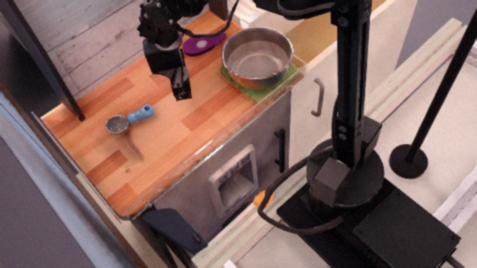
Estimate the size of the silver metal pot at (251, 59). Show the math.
Physical size: about 12.0 cm
Edges: (226, 41), (286, 71)
Size in the image = sqrt((286 - 226)^2 + (71 - 41)^2) = 67 px
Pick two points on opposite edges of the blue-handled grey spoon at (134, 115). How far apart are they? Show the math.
Physical size: about 8.3 cm
Edges: (107, 130), (152, 107)
Size in the image = sqrt((152 - 107)^2 + (130 - 107)^2) = 51 px
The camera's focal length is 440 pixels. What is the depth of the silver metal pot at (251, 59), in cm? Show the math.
Depth = focal length * physical size / size in the image = 440 * 12.0 / 67 = 78.8 cm
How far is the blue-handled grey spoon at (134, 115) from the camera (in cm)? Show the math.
Depth = focal length * physical size / size in the image = 440 * 8.3 / 51 = 71.6 cm
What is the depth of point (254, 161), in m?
0.888
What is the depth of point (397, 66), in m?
1.425
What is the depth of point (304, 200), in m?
0.617
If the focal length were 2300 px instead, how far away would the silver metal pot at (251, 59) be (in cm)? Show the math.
Depth = focal length * physical size / size in the image = 2300 * 12.0 / 67 = 411.9 cm
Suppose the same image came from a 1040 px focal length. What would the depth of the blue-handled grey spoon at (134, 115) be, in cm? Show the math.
Depth = focal length * physical size / size in the image = 1040 * 8.3 / 51 = 169.3 cm
